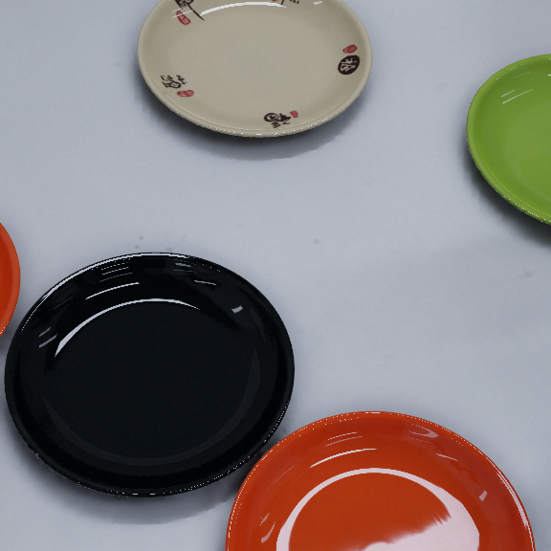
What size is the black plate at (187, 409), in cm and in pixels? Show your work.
Physical size ~ 15.1 cm
Edges: (3, 374), (294, 374)
Size in the image = 294 - 3 = 291 px
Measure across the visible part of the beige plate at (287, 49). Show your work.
Physical size ~ 15.0 cm
Edges: (137, 53), (372, 53)
Size in the image = 372 - 137 = 235 px
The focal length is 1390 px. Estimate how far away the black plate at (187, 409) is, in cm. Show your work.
Depth = focal length * physical size / size in the image = 1390 * 15.1 / 291 = 72.1 cm
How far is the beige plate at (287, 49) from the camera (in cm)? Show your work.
Depth = focal length * physical size / size in the image = 1390 * 15.0 / 235 = 88.7 cm
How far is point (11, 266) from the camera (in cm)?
76.2
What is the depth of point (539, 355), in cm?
77.7
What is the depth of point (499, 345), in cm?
77.8
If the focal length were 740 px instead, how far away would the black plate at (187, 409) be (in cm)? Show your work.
Depth = focal length * physical size / size in the image = 740 * 15.1 / 291 = 38.4 cm
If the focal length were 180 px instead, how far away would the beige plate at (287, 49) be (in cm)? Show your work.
Depth = focal length * physical size / size in the image = 180 * 15.0 / 235 = 11.5 cm
